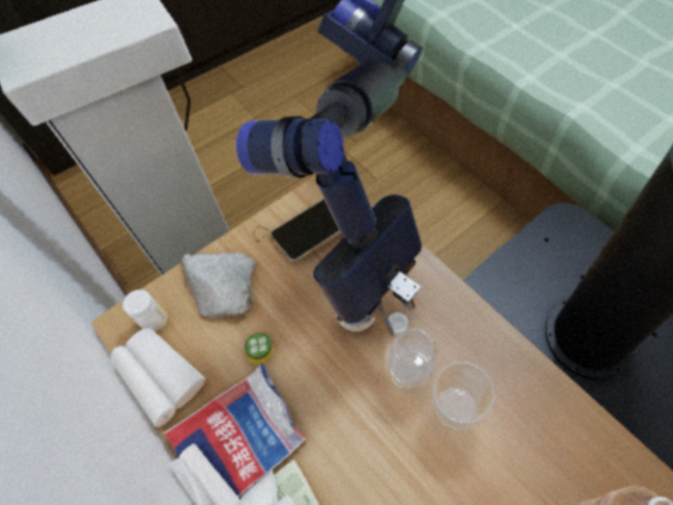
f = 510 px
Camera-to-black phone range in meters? 0.860 m.
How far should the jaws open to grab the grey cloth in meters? 0.097 m.
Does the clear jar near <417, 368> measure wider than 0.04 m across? Yep.
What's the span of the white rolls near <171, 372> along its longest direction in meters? 0.126 m.
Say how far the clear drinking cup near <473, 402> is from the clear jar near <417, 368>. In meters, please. 0.110 m.
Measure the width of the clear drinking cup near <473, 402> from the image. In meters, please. 0.081 m.
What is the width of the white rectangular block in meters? 0.139 m.
